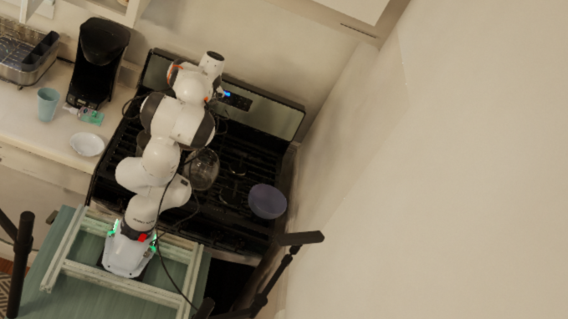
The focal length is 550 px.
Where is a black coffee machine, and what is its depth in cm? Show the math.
Pixel: (106, 58)
Endpoints: (84, 106), (108, 20)
Size in the image = sqrt((108 - 84)^2 + (106 - 20)^2) = 89 px
Physical size ≈ 39.0 cm
Distance from the camera = focal length * physical size / size in the image = 550 * 39.0 / 89 = 241.0 cm
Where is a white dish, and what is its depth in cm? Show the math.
Pixel: (82, 146)
Endpoints: (70, 144), (104, 144)
Size in the image = 104 - 70 = 34 px
Physical size ≈ 13.5 cm
Distance from the camera = focal length * physical size / size in the image = 550 * 13.5 / 34 = 218.4 cm
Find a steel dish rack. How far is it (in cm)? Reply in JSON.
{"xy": [7, 54], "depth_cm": 247.9}
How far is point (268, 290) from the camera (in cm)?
174.5
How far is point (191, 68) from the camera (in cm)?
188.2
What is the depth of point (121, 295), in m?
1.91
